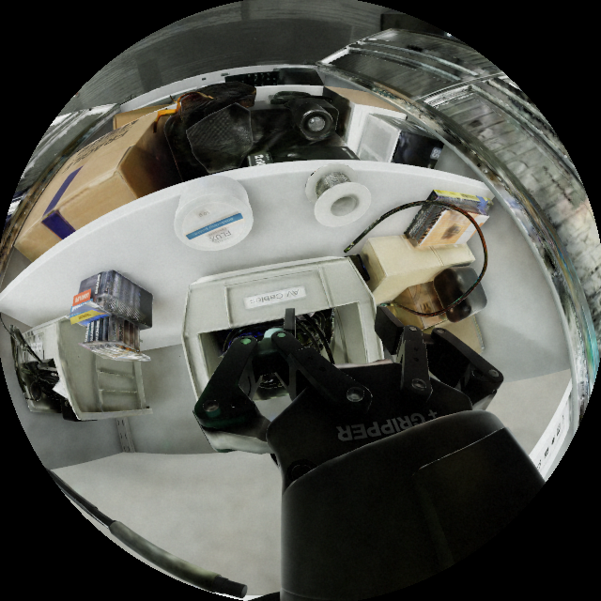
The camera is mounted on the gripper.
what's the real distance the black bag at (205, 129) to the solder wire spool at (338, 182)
~0.252 m
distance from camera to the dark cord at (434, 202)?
Somewhere near 0.183 m.
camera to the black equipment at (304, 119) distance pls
Close to 0.281 m.
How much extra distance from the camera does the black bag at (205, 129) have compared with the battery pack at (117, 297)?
0.046 m farther.
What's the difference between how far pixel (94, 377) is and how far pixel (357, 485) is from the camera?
Something like 0.190 m.
